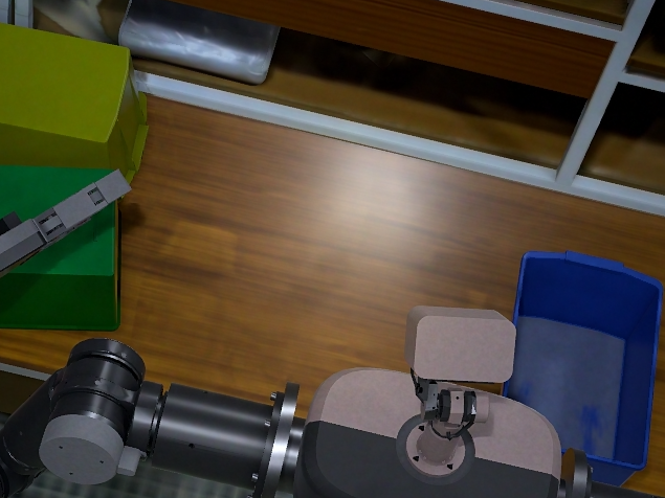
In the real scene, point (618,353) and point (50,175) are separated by 0.91 m, point to point.
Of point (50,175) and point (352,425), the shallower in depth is point (352,425).
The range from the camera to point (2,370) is 2.90 m.
